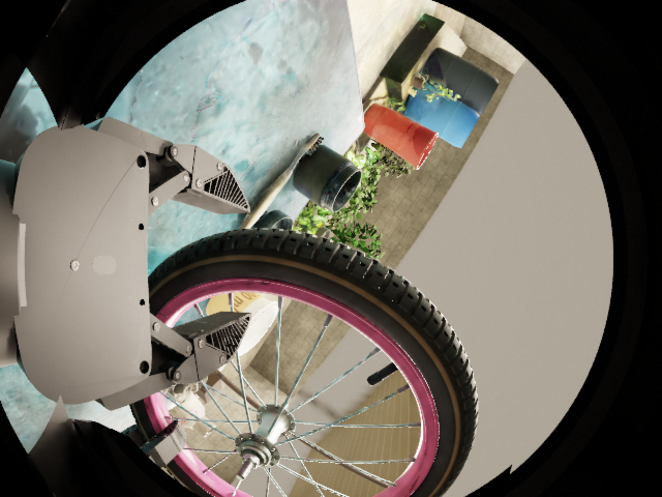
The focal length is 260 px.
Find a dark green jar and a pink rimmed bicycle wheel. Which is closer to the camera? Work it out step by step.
Dark green jar: pixel (331, 184), depth ≈ 36.8 cm
Pink rimmed bicycle wheel: pixel (231, 255), depth ≈ 19.3 cm
Compare the depths: 19.3 < 36.8
Answer: pink rimmed bicycle wheel
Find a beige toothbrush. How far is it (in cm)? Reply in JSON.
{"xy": [263, 203], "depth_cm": 34.2}
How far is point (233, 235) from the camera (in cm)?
20.0
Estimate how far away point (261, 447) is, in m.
0.173
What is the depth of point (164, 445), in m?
0.186
